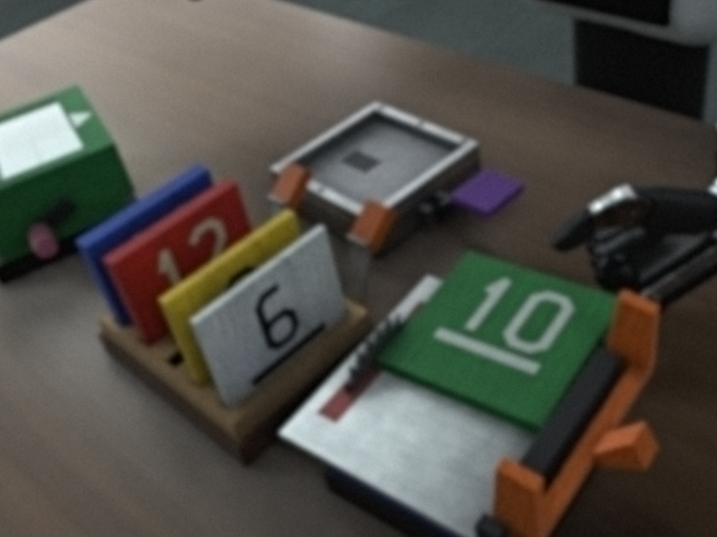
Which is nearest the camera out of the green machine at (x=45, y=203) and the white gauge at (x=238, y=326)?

white gauge

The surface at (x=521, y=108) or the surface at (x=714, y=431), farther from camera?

surface at (x=521, y=108)

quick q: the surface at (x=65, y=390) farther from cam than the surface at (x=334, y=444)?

Yes

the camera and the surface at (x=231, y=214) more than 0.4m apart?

Yes

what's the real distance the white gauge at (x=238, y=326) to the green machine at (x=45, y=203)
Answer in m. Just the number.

0.310

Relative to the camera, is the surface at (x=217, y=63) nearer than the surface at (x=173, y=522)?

No

